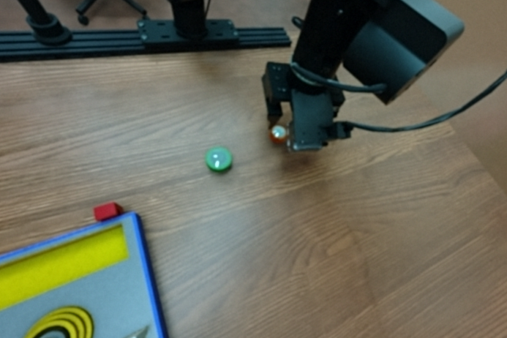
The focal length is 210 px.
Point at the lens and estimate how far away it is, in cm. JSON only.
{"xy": [216, 154], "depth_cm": 33.3}
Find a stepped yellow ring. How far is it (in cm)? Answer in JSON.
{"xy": [63, 311], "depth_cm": 21.5}
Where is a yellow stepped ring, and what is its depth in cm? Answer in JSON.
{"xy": [73, 317], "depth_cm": 21.1}
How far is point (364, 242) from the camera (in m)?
0.362
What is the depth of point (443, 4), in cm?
51.7
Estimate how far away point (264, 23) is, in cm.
181.7
